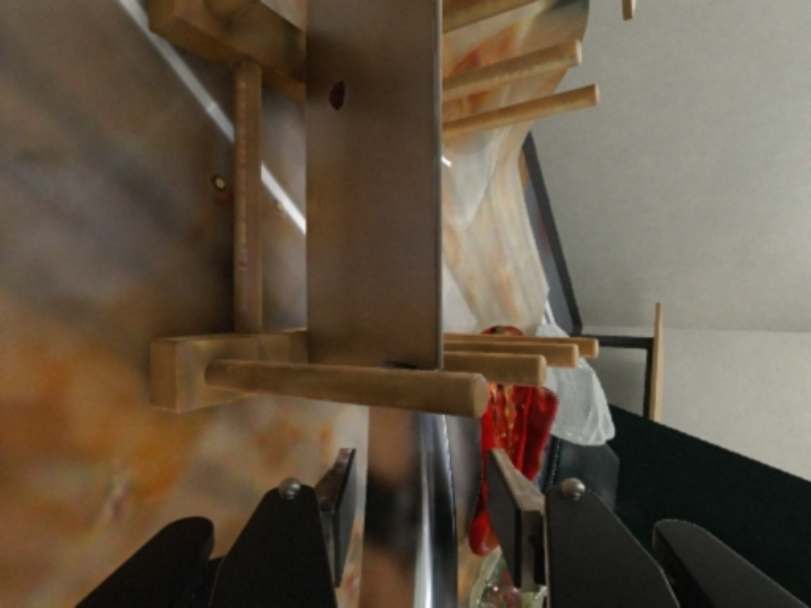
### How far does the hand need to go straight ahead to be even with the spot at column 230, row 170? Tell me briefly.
The spot at column 230, row 170 is 1.1 inches ahead.

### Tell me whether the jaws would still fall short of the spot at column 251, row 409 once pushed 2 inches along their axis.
No

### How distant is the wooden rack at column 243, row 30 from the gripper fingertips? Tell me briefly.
That's about 6.2 inches.

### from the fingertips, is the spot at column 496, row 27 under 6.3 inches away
No

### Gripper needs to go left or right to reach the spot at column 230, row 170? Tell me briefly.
Left.

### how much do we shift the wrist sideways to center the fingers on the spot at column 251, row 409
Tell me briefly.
For the spot at column 251, row 409: 2.5 inches left.

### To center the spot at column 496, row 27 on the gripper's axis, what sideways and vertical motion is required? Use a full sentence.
It's 1.9 inches right and 8.3 inches up in the gripper's frame.

